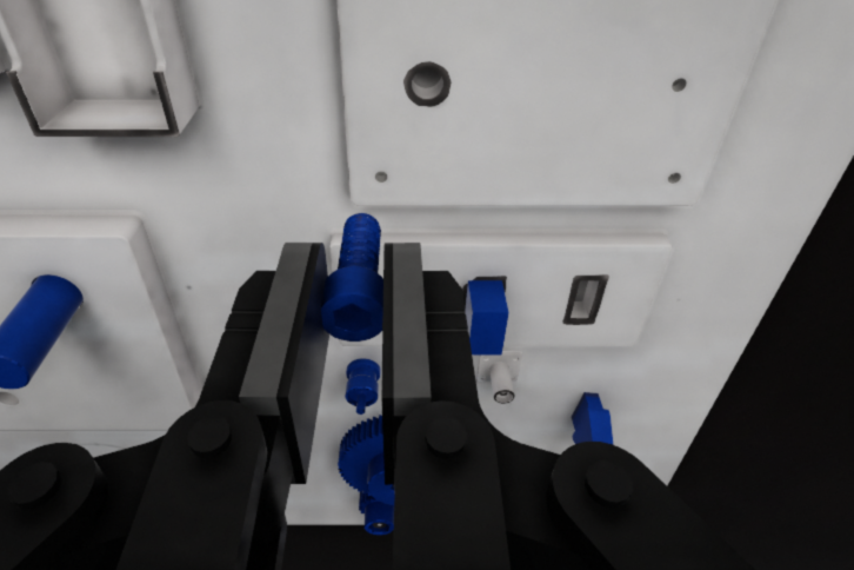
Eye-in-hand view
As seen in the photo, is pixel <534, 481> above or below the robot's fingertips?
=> below
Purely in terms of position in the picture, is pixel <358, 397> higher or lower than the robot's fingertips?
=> lower
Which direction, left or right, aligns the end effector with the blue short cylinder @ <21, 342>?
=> left
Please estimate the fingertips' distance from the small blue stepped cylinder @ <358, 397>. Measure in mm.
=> 132 mm
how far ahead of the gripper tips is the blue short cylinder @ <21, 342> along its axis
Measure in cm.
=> 3.9 cm
